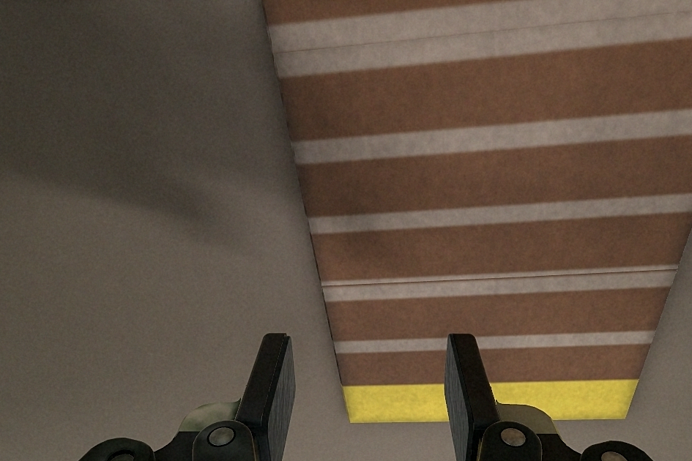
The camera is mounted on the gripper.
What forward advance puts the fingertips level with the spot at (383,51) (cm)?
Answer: approx. 2.9 cm
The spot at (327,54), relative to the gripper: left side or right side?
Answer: left
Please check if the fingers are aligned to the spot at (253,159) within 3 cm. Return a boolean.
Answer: false
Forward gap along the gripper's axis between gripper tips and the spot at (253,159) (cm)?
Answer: approx. 4.1 cm
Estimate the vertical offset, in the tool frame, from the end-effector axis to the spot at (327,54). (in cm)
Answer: 8.0 cm up
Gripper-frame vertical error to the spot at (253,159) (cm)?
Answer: 4.8 cm up
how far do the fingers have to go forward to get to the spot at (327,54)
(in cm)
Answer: approx. 3.1 cm
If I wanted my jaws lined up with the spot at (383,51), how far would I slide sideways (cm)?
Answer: 0.4 cm to the right
